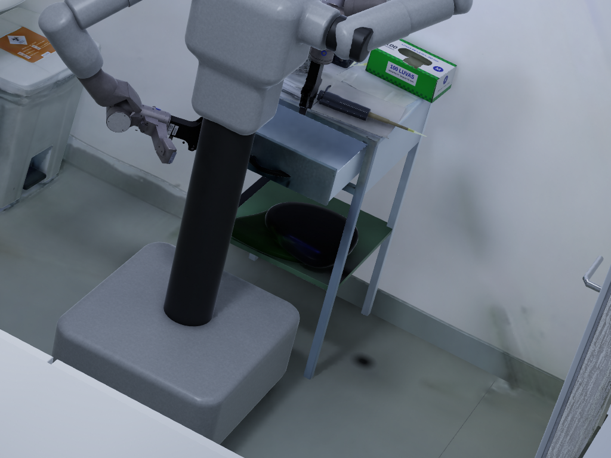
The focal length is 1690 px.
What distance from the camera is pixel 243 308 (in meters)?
4.415

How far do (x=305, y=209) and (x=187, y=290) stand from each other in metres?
0.545

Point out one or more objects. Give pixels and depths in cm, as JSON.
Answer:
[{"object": "dark grey pipette", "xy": [341, 104], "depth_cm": 428.1}, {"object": "white sheet", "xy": [374, 87], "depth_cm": 442.6}, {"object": "glove box", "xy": [406, 64], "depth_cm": 441.8}]

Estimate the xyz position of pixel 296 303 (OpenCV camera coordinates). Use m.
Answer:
(-0.025, 0.216, 4.915)

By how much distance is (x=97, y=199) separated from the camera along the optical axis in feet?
16.822

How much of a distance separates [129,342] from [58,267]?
2.258ft

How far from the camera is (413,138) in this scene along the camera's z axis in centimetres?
452.3

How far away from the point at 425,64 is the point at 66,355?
1229 mm

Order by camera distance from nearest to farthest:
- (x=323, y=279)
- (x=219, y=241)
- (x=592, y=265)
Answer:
(x=592, y=265)
(x=219, y=241)
(x=323, y=279)

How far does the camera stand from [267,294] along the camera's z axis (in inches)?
176.59

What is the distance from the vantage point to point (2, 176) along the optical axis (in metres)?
4.866

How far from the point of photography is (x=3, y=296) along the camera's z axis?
4.654 metres

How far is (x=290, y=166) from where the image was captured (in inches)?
163.53

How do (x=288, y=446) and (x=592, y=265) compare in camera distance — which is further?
(x=288, y=446)

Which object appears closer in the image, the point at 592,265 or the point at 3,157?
the point at 592,265

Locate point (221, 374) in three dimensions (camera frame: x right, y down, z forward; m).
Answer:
(-0.207, 0.361, 4.177)

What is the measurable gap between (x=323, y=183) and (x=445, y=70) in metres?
0.541

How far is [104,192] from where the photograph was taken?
16.948 ft
